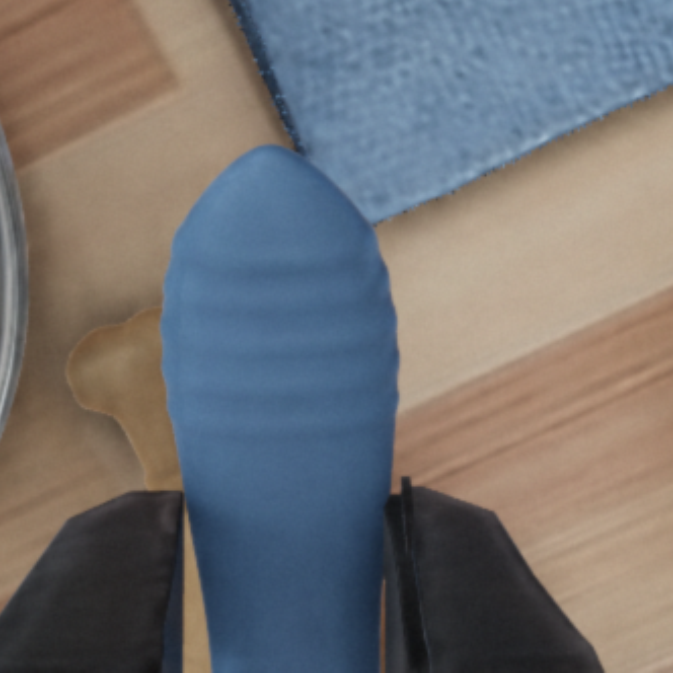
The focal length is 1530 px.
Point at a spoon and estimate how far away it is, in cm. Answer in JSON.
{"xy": [309, 552], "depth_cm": 15.6}
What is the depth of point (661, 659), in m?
0.250
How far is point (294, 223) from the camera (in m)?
0.128
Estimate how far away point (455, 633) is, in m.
0.129
